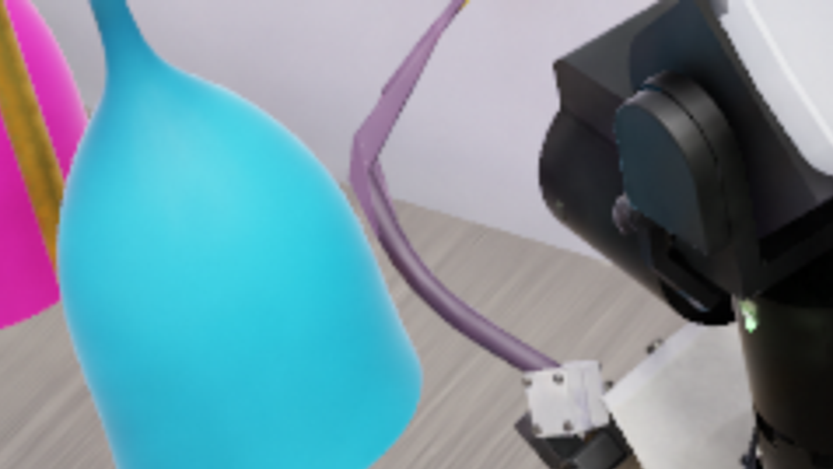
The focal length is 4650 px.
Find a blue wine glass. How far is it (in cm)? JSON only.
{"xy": [239, 369], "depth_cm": 114.1}
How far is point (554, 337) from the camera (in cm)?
147.7
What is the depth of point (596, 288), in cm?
149.1
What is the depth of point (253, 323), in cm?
113.6
